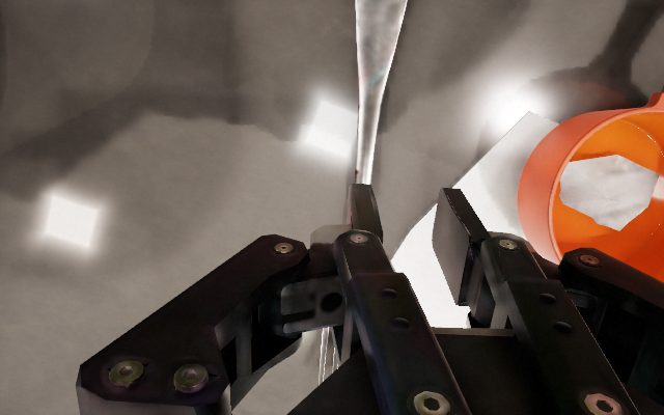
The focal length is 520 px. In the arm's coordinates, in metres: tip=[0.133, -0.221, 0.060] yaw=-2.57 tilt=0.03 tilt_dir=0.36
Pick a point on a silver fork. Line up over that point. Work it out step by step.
Silver fork: pixel (385, 36)
Spot straight below the gripper: (384, 154)
Offset right in the image ≈ -0.005 m
Offset up in the image ≈ 0.050 m
Image right, in the arm's axes = (cos(yaw), sin(yaw)) = (cos(-2.57), sin(-2.57)) = (-0.841, -0.541)
Image up, in the arm's axes = (-sin(yaw), cos(yaw)) = (0.541, -0.841)
Move = offset right × image right + offset up × image up = -0.005 × (-0.841, -0.541) + 0.050 × (0.541, -0.841) = (0.031, -0.039) m
Target = tip + move = (0.133, -0.221) + (0.031, -0.039) = (0.164, -0.260) m
Distance to move = √(0.031² + (-0.039)²) = 0.050 m
Lined up to begin with (within 0.02 m)? 0.050 ≥ 0.02, so no
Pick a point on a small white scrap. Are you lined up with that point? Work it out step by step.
Small white scrap: pixel (610, 198)
Spot straight below the gripper: (384, 154)
Offset right in the image ≈ 0.094 m
Offset up in the image ≈ -0.008 m
Image right, in the arm's axes = (cos(yaw), sin(yaw)) = (cos(-2.57), sin(-2.57)) = (-0.841, -0.541)
Image up, in the arm's axes = (-sin(yaw), cos(yaw)) = (0.541, -0.841)
Move = offset right × image right + offset up × image up = 0.094 × (-0.841, -0.541) + (-0.008) × (0.541, -0.841) = (-0.083, -0.044) m
Target = tip + move = (0.133, -0.221) + (-0.083, -0.044) = (0.050, -0.265) m
Distance to move = √((-0.083)² + (-0.044)²) = 0.094 m
Lined up (within 0.02 m)? 0.094 ≥ 0.02, so no
